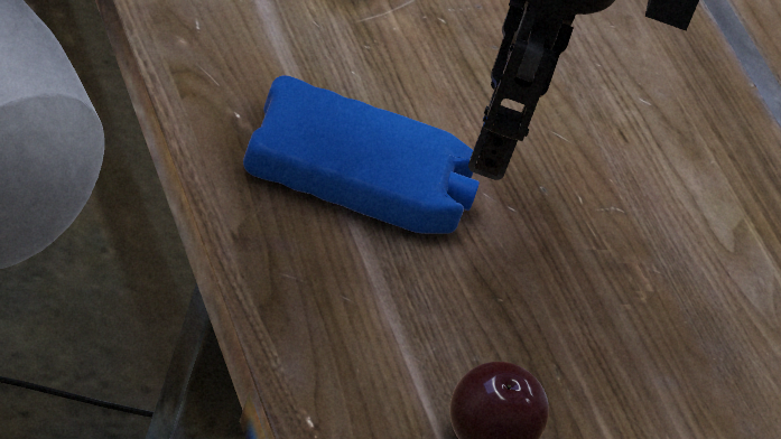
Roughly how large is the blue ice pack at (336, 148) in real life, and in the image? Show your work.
Actual size: about 13.7 cm
Edges: (262, 122), (474, 197)
Size in the image = sqrt((474 - 262)^2 + (197 - 122)^2) = 225 px
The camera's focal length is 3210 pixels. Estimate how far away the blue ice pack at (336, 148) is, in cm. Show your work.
Distance from the camera = focal length * actual size / size in the image = 3210 * 13.7 / 225 = 195.5 cm
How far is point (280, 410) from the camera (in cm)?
177.4
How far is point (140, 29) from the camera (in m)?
2.02
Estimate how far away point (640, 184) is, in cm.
205.0
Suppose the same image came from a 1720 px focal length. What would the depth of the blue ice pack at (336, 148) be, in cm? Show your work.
Distance from the camera = focal length * actual size / size in the image = 1720 * 13.7 / 225 = 104.7 cm
